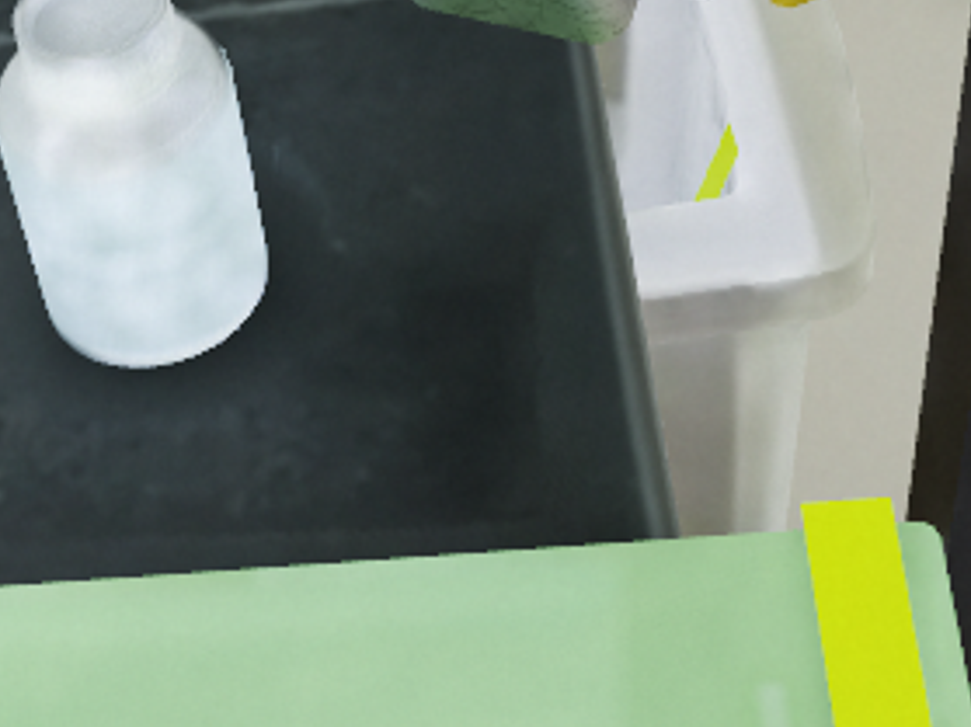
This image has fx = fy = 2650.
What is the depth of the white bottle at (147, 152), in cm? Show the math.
Actual size ~ 5.0 cm
Endpoints: (13, 192), (242, 125)
Apparent size = sqrt((242 - 13)**2 + (192 - 125)**2) = 239 px
Depth = focal length * actual size / apparent size = 2650 * 5.0 / 239 = 55.4 cm
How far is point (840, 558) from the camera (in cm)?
53.4
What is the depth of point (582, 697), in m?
0.523
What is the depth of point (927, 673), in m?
0.518
